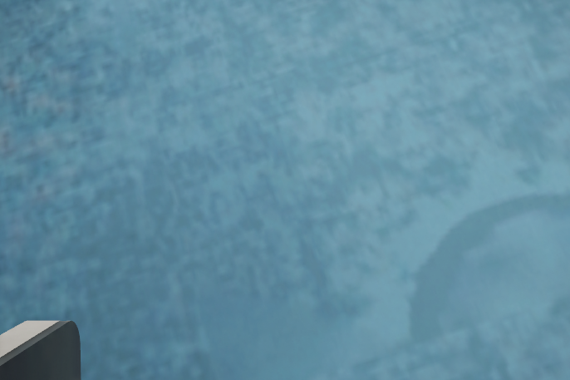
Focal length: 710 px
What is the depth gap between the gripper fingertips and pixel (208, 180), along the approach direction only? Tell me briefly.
About 15.1 cm along the axis.
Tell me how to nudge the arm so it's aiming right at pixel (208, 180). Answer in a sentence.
I'd say 4.7 cm to the left and 2.7 cm up.
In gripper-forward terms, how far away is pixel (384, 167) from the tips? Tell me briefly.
Roughly 14.6 cm ahead of the tips.
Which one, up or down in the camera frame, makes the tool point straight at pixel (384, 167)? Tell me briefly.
Up, as the camera sees it.
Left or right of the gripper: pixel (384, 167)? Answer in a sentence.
The answer is right.
